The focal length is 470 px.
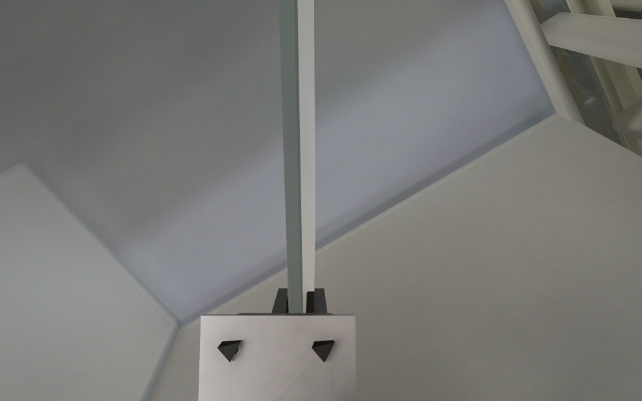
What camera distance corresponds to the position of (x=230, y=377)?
81 mm

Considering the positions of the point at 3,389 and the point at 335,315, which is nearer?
the point at 335,315

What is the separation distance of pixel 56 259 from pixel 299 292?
19.24 inches

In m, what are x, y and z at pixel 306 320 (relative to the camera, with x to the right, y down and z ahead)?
(-0.003, 0.021, 0.083)

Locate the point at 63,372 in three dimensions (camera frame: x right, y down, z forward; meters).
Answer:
(-0.256, 0.171, 0.470)

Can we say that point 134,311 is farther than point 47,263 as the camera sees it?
Yes

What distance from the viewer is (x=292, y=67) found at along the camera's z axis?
0.120 m

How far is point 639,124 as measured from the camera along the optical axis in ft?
1.439

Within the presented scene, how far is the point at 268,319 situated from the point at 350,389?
1.8cm

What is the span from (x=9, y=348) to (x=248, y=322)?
462mm

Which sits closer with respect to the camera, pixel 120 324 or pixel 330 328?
pixel 330 328

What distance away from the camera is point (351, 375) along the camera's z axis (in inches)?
3.21

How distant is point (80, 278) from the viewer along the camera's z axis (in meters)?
0.552

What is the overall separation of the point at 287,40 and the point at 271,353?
7.5 cm

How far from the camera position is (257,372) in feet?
0.267

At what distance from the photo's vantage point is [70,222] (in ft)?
1.919

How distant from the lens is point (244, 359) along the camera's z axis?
8.2 cm
